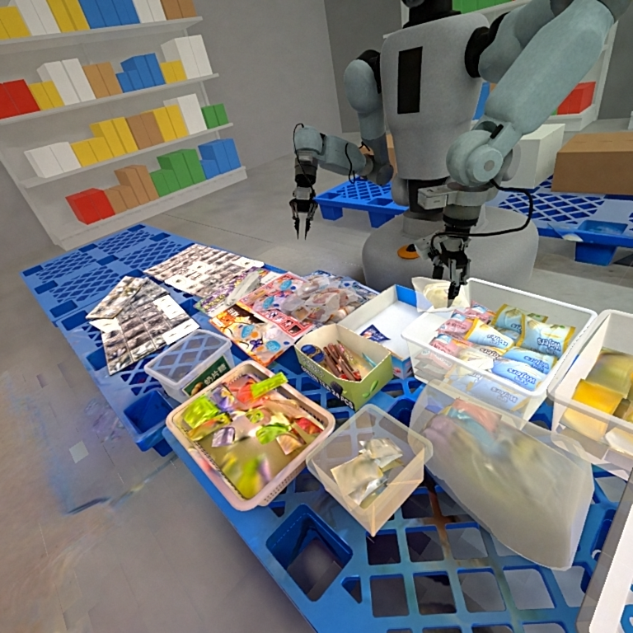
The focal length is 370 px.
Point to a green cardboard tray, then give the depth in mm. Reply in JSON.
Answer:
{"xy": [362, 395], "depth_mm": 855}

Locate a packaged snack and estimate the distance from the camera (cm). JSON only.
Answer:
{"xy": [428, 297], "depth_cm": 79.0}

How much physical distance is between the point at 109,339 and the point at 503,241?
139.3 cm

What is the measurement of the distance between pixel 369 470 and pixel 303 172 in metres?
0.849

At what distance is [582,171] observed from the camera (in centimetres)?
157.3

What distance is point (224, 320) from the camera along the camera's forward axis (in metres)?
1.268

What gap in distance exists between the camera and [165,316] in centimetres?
141.1

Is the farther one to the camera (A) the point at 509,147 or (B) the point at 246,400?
(B) the point at 246,400

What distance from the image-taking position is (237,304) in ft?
4.340

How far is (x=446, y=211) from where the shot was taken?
71.9 centimetres

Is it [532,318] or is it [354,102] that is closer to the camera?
[532,318]

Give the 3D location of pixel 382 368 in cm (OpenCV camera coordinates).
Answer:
(15.9, 12.4, 87.8)

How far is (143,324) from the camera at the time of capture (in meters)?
1.382

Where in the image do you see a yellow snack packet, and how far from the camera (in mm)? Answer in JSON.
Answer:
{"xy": [614, 370], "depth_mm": 726}

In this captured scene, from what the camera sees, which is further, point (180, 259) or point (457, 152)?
point (180, 259)

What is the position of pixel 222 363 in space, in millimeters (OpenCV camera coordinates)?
(-257, 129, 997)

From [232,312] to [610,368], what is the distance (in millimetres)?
1052

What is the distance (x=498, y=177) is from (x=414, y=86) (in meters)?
0.440

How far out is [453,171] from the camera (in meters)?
0.666

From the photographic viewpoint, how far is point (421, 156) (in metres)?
1.049

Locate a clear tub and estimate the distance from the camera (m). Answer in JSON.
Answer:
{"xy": [327, 457], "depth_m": 0.695}
